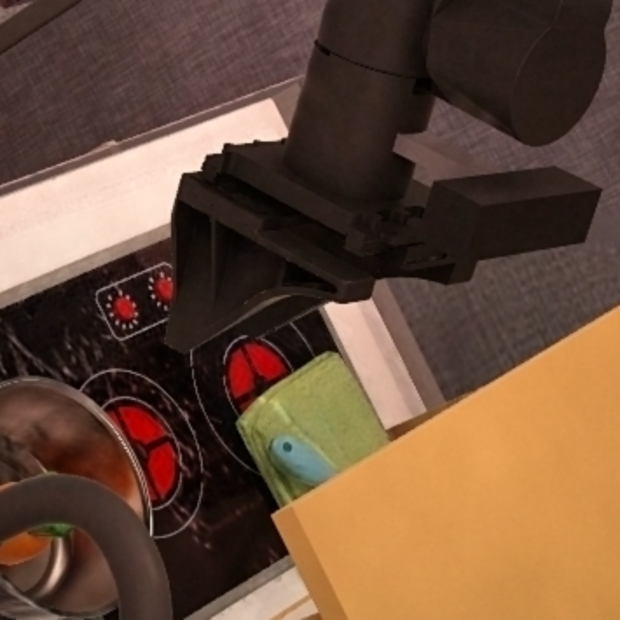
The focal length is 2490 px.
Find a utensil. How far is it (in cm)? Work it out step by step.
Position in the image: (315, 474)
Opposite edges: (291, 478), (311, 447)
Size in the image = √((311 - 291)² + (478 - 447)²) = 37 px
Actual size ≈ 2.0 cm
Distance from the camera = focal length × actual size / size in the image = 2490 × 2.0 / 37 = 134.6 cm
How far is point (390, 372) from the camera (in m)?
1.462
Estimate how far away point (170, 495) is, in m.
1.287
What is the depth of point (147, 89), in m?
1.634
